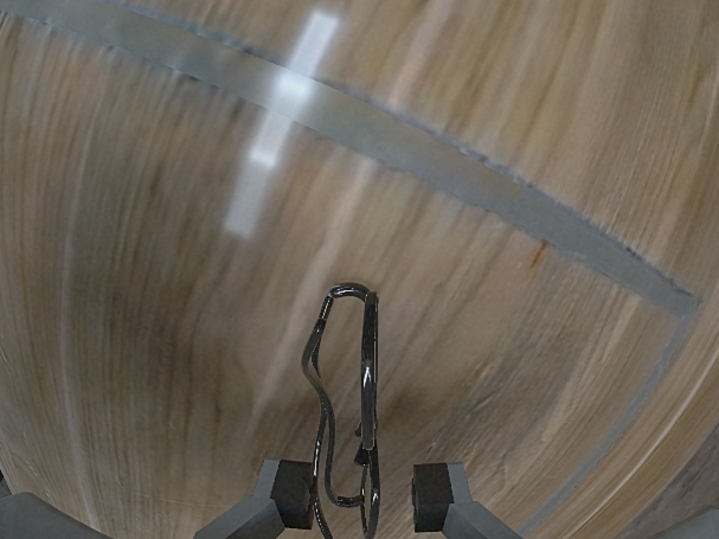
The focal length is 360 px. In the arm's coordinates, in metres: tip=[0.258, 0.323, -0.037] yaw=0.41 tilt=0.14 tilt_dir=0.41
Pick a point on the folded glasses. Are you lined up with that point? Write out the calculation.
Folded glasses: pixel (371, 463)
Where the gripper would land: (350, 374)
Gap right in the image ≈ 0.005 m
Gap up in the image ≈ -0.031 m
Image right, in the arm's axes = (cos(yaw), sin(yaw)) = (cos(0.41), sin(0.41)) = (0.917, 0.399)
Image up, in the arm's axes = (-sin(yaw), cos(yaw)) = (-0.399, 0.917)
Move = gap right · image right + gap up · image up = 0.005 · (0.917, 0.399) + (-0.031) · (-0.399, 0.917) = (0.017, -0.026) m
Target = tip + move = (0.258, 0.323) + (0.017, -0.026) = (0.275, 0.297) m
Distance to move = √(0.017² + (-0.026)²) = 0.031 m
Lined up (within 0.02 m)? 0.031 ≥ 0.02, so no
